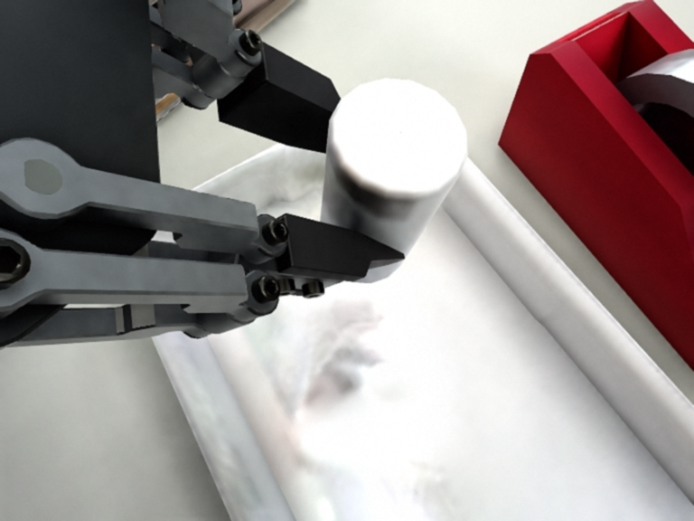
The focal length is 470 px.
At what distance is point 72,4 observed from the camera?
78 millimetres

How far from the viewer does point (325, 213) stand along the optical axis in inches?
5.87

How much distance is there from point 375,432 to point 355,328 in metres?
0.056

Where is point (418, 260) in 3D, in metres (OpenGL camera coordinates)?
(0.042, 0.000, -0.278)

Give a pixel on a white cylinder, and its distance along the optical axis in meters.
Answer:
(393, 172), 0.113 meters

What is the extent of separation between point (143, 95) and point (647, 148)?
21.0cm

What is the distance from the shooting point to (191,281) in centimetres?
7.2

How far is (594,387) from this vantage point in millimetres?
244

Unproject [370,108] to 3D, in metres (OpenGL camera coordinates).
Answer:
(0.006, 0.038, -0.118)

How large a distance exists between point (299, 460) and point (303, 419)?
20 mm

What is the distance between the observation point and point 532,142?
0.271 metres

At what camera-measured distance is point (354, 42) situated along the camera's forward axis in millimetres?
348

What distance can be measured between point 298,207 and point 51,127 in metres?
0.230

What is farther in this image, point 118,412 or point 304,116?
point 118,412

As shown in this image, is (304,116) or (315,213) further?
(315,213)

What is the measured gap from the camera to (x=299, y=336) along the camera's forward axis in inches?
10.53

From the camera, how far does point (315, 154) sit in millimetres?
278

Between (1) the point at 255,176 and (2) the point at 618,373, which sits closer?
(2) the point at 618,373
